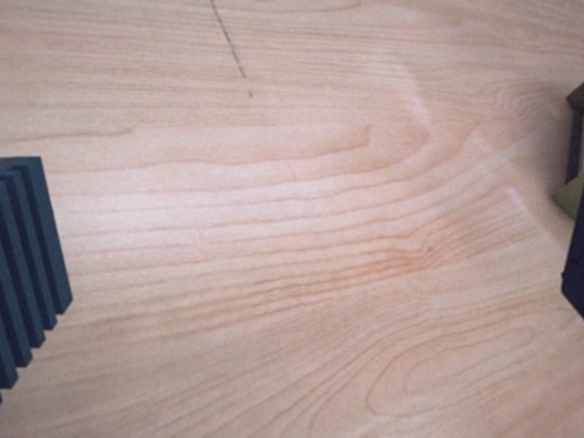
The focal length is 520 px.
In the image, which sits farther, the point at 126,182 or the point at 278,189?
the point at 278,189

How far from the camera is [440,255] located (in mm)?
268

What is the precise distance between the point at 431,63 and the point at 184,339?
0.266m

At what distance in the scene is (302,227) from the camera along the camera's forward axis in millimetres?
228

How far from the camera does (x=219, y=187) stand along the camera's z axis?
0.704 feet

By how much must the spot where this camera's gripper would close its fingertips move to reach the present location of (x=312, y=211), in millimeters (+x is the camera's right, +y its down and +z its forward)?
(7, -5, 157)

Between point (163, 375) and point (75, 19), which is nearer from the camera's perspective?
point (163, 375)

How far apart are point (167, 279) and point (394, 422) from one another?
0.344 ft

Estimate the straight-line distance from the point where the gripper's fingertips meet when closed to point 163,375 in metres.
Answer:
0.111

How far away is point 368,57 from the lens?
1.047 feet

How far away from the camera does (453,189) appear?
0.989ft

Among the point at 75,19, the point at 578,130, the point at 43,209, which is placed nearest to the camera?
the point at 43,209

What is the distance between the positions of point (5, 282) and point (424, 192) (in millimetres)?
247

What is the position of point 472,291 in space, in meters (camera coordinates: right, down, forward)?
(0.092, 0.037, 0.268)

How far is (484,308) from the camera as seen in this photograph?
10.49 inches

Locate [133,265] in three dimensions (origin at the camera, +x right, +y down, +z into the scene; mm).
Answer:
(-54, 16, 180)

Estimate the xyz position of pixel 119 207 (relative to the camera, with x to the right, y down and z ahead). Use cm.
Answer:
(-6.1, -0.4, 18.7)

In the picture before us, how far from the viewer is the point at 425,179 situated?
29.2 cm

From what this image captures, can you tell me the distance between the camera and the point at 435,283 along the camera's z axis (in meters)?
0.256

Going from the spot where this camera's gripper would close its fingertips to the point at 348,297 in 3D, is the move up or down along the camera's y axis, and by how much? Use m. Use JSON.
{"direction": "down", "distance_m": 0.032}

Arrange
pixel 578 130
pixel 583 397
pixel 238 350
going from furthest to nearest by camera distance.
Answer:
pixel 578 130 > pixel 583 397 > pixel 238 350

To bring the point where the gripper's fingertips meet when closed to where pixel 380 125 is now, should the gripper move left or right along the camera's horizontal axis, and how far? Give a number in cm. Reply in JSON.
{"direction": "right", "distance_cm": 4.6}

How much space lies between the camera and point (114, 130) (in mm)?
201

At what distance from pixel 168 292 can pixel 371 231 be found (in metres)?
0.107

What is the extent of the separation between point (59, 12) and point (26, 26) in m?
0.017

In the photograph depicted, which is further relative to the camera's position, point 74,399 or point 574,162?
point 574,162

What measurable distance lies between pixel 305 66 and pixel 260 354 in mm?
162
